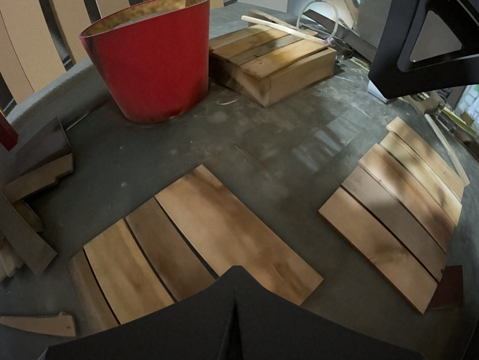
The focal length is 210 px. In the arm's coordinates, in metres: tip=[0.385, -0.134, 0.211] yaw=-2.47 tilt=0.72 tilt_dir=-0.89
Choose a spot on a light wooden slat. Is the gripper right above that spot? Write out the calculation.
Light wooden slat: at (384, 250)
Where the gripper would land: (239, 292)
Offset right in the picture ~ 0.186 m
Offset up in the picture ~ 0.033 m
Picture right, in the arm's axes = (cos(yaw), sin(yaw)) = (cos(-2.47), sin(-2.47)) = (-0.783, -0.622)
Picture up, in the arm's axes = (-sin(yaw), cos(yaw)) = (0.622, -0.783)
Move = offset right * picture right + offset up * picture up = 0.186 * (-0.783, -0.622) + 0.033 * (0.622, -0.783) = (-0.125, -0.142) m
Target = tip + move = (0.385, -0.134) + (-0.125, -0.142) = (0.260, -0.276) m
Distance to move = sqrt((-0.125)**2 + (-0.142)**2) = 0.189 m
Lined up (within 0.02 m)? 0.189 >= 0.02, so no
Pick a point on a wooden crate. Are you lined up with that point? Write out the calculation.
Wooden crate: at (301, 72)
Where the gripper would land: (239, 292)
Offset right in the picture ~ 0.117 m
Offset up in the picture ~ 0.359 m
Picture right, in the arm's axes = (cos(yaw), sin(yaw)) = (cos(-2.47), sin(-2.47)) = (-0.783, -0.622)
Picture up, in the arm's axes = (-sin(yaw), cos(yaw)) = (0.622, -0.783)
Move = offset right * picture right + offset up * picture up = 0.117 * (-0.783, -0.622) + 0.359 * (0.622, -0.783) = (0.132, -0.354) m
Target = tip + move = (0.385, -0.134) + (0.132, -0.354) = (0.517, -0.488) m
Distance to move = sqrt(0.132**2 + (-0.354)**2) = 0.378 m
Lined up (within 0.02 m)? 0.378 >= 0.02, so no
